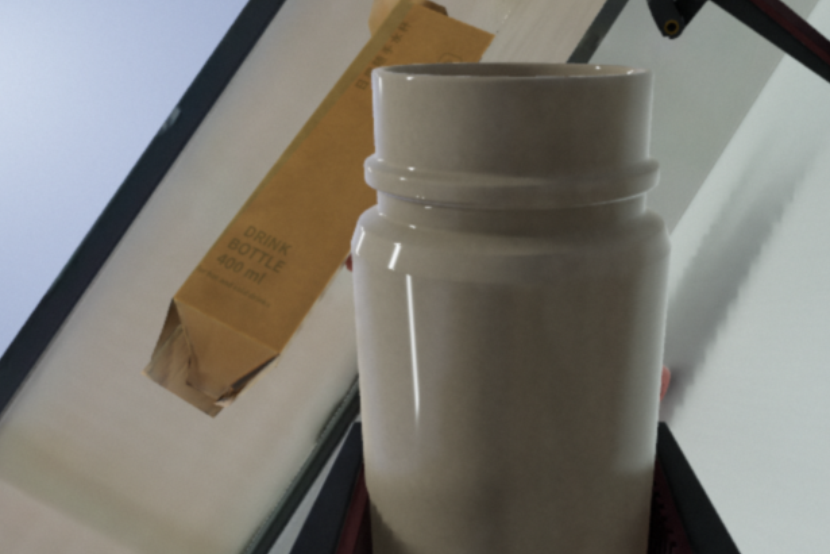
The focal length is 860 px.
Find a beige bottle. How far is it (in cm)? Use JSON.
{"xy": [509, 179], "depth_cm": 12.6}
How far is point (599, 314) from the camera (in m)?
0.133
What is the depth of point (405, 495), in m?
0.149
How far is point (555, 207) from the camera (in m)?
0.128
